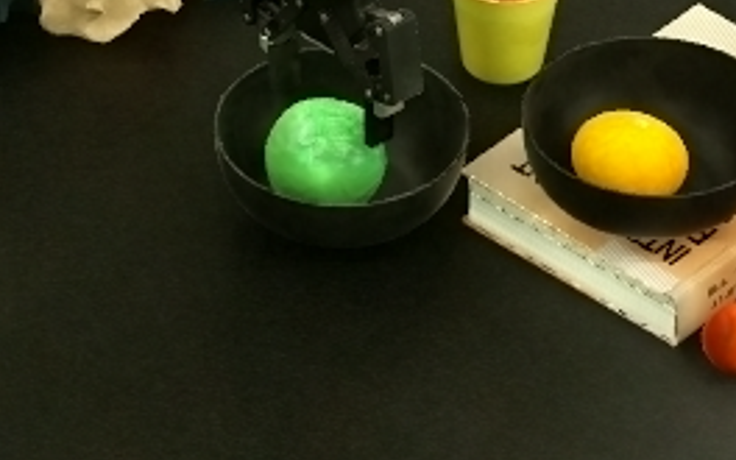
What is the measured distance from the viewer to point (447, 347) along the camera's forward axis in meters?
2.855

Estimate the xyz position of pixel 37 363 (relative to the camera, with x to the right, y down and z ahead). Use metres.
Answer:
(-0.213, 0.086, 2.839)

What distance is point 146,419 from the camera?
2800 millimetres

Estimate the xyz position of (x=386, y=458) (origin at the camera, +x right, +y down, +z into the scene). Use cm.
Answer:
(1.1, 14.4, 277.5)

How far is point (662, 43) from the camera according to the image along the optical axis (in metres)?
2.932

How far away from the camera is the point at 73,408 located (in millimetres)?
2808

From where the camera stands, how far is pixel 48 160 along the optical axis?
2996 millimetres

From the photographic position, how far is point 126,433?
2.790 metres

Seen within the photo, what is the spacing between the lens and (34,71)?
3070mm

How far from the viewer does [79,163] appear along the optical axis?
9.823 ft

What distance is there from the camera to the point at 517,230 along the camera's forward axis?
291.7 cm

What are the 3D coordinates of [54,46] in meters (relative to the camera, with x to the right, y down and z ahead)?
(-0.220, -0.129, 3.092)
